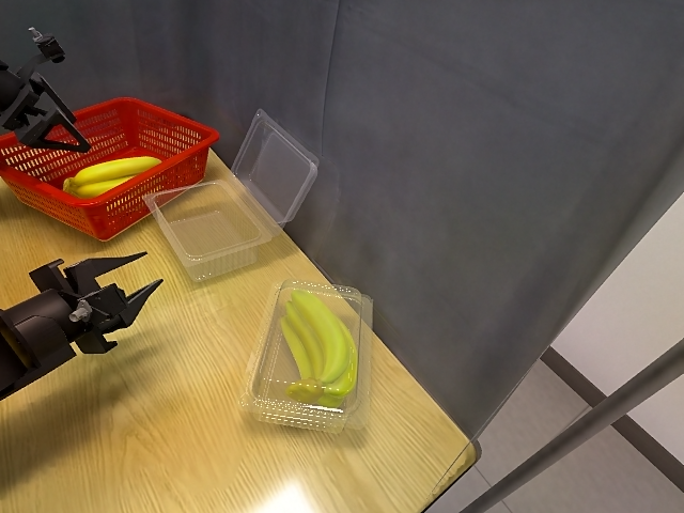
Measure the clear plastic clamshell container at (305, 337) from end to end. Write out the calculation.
Real size ≈ 19.2 cm
Endpoints: (299, 427), (322, 283)
Size in the image = sqrt((322 - 299)^2 + (427 - 283)^2) = 146 px
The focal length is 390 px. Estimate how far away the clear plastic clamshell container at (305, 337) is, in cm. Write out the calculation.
Depth = focal length * real size / size in the image = 390 * 19.2 / 146 = 51.3 cm
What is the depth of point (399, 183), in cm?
54.4
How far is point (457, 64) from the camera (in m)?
0.423
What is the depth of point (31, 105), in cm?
53.4
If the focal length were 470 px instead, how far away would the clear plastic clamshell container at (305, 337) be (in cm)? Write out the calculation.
Depth = focal length * real size / size in the image = 470 * 19.2 / 146 = 61.8 cm
